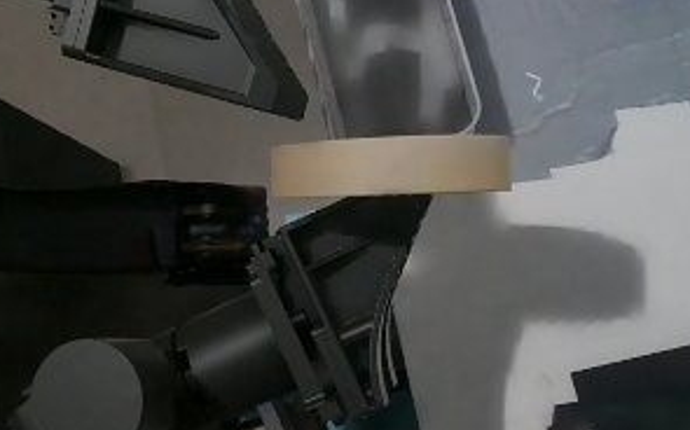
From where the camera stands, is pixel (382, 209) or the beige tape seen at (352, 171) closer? the beige tape seen at (352, 171)
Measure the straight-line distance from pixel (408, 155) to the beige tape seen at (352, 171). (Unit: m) 0.024 metres
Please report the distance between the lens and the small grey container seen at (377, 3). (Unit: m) 0.707 metres
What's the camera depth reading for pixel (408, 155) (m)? 0.428 metres
